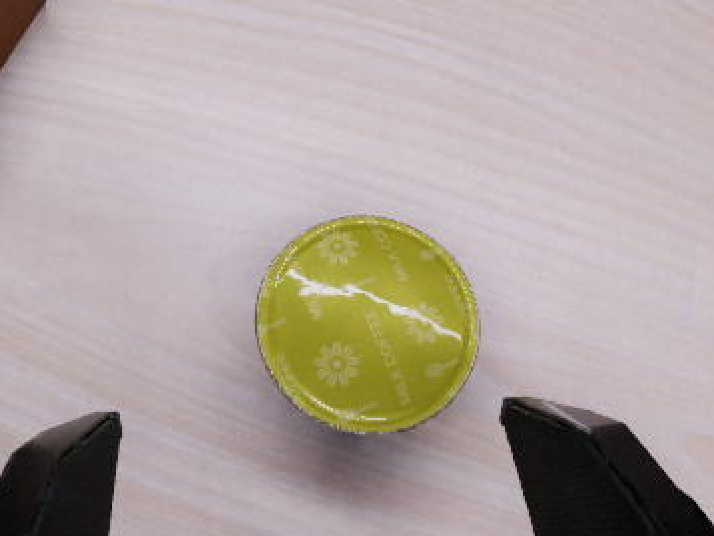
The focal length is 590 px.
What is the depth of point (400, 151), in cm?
19.1
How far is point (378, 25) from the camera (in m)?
0.211
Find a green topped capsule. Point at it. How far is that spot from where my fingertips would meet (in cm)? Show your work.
Where the fingertips would meet: pixel (319, 424), depth ≈ 10.7 cm
Green topped capsule: pixel (339, 300), depth ≈ 13.3 cm
Forward = object depth − fingertip depth = 13.3 − 10.7 = 2.6 cm
Right of the fingertips ≈ 0.6 cm
Down from the fingertips ≈ -2.3 cm
Distance = √(forward² + right² + down²) = √(2.6² + 0.6² + (-2.3)²) = 3.5 cm
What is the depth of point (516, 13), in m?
0.217
